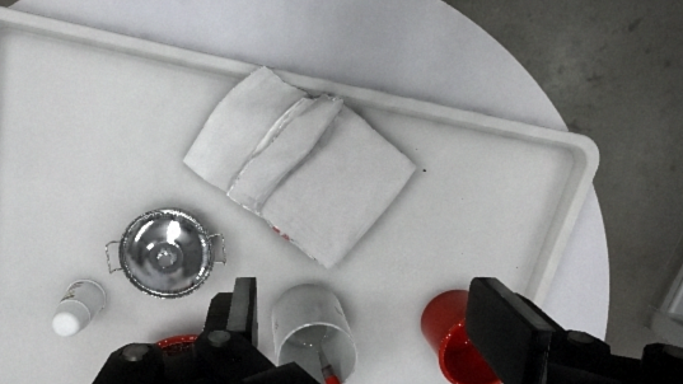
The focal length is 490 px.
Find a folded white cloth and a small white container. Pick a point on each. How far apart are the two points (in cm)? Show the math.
Folded white cloth: pixel (298, 173), depth ≈ 51.3 cm
Small white container: pixel (73, 318), depth ≈ 49.4 cm
Offset across the image ≈ 27.0 cm
Depth offset = 51.3 − 49.4 = 1.9 cm
Total distance = √(offset across the image² + depth offset²) = √(27.0² + 1.9²) = 27.1 cm
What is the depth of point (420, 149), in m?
0.53
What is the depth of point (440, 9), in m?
0.50
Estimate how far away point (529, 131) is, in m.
0.51
